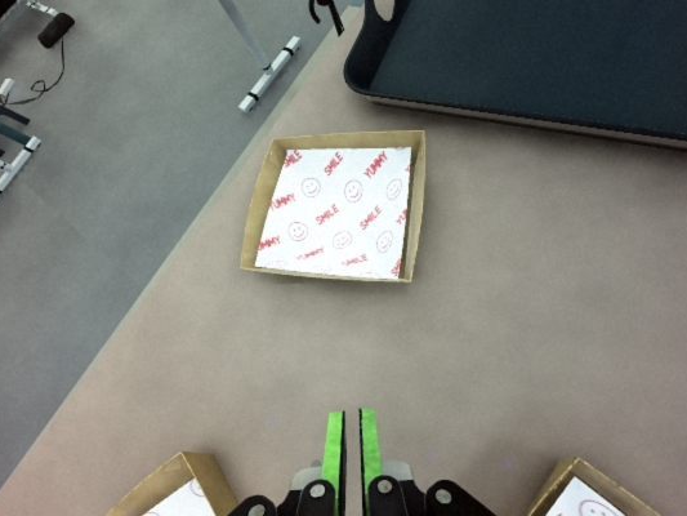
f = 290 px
distance camera to the brown paper box @ (264,188) (mm) = 273
the spot at (490,58) depth from viewpoint (mm) = 265
the white printed paper @ (317,231) camera range (mm) = 271
the spot at (584,141) depth (mm) = 221
the spot at (289,241) depth (from camera) (mm) = 266
the spot at (473,336) depth (from camera) (mm) = 207
range to the spot at (264,416) (mm) = 240
